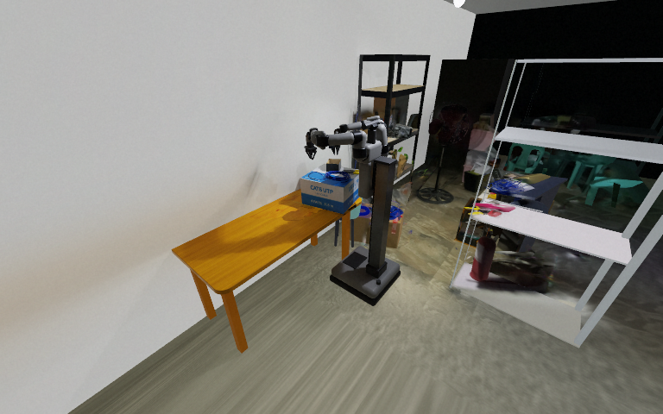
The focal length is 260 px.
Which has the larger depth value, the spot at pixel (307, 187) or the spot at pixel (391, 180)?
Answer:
spot at pixel (307, 187)
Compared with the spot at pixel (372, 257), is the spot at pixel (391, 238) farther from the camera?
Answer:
yes
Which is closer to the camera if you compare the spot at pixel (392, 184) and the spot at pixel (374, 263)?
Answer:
spot at pixel (392, 184)
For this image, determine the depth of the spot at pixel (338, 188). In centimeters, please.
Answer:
206
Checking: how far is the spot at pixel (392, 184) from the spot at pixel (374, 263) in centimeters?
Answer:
73
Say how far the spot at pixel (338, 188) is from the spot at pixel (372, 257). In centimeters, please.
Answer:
66
